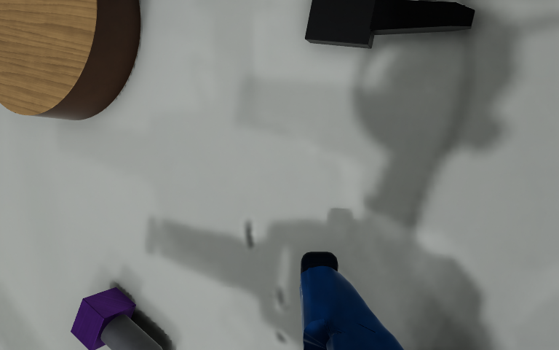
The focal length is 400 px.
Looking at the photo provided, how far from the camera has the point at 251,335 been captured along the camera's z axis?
0.574ft

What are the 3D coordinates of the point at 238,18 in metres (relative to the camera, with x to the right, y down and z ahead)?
(-0.018, -0.067, 0.174)

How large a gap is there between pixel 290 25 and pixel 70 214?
15.8 cm

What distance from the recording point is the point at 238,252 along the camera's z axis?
177 millimetres

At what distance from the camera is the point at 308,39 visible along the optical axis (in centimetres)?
15.4

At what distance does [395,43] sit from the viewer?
0.146 metres

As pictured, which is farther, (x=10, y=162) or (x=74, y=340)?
(x=10, y=162)

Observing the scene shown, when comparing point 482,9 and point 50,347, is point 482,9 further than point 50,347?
No

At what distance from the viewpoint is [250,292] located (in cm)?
17.4

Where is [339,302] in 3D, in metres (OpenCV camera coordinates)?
(0.015, 0.031, 0.098)

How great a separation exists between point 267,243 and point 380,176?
0.181 ft

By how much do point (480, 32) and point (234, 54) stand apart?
0.096 m

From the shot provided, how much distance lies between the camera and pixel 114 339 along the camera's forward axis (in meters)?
0.186

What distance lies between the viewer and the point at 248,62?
17.2 cm

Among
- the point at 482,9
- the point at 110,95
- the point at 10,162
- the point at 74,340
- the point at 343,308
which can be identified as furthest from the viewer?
the point at 10,162

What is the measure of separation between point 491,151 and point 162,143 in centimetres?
14.0

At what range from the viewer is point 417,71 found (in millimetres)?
142
